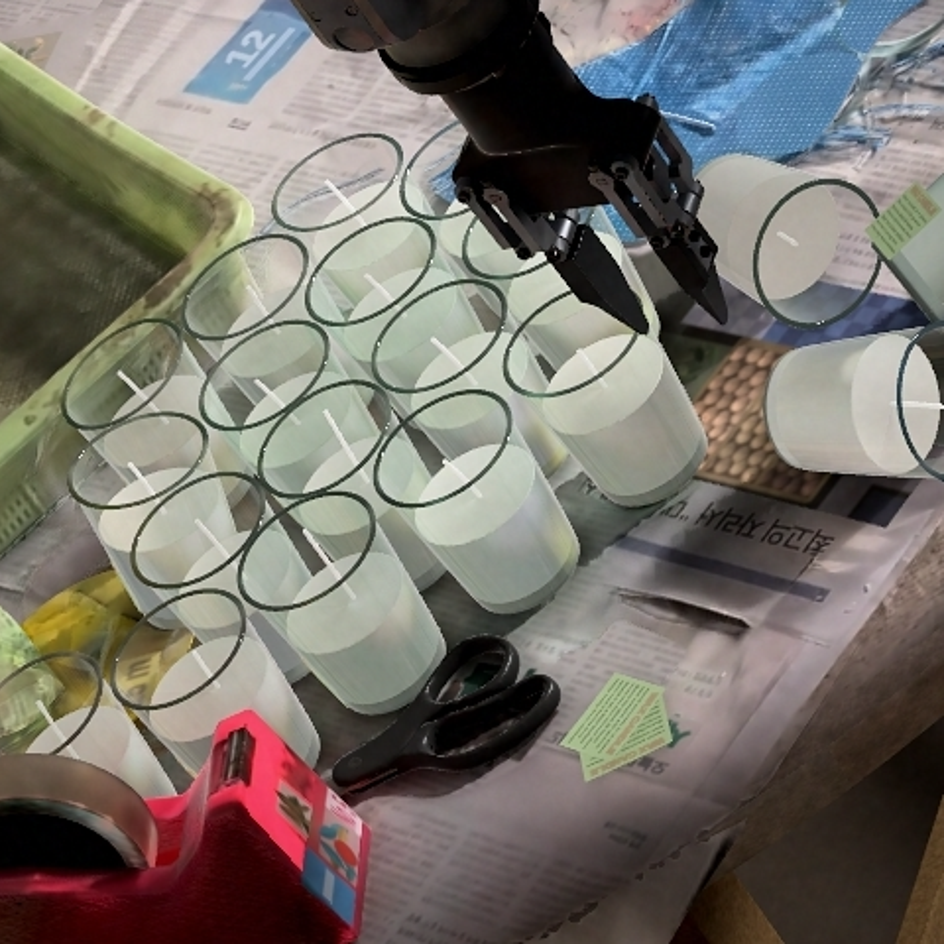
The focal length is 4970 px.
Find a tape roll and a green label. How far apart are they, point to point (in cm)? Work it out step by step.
Tape roll: pixel (69, 815), depth ~ 212.3 cm
Green label: pixel (604, 712), depth ~ 214.8 cm
Gap across the image ~ 23.4 cm
Depth gap = 214.8 - 212.3 = 2.5 cm
Total distance = sqrt(gap across the image**2 + depth gap**2) = sqrt(23.4**2 + 2.5**2) = 23.5 cm
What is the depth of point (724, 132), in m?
2.40
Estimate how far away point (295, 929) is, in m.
2.13
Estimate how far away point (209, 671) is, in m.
2.20
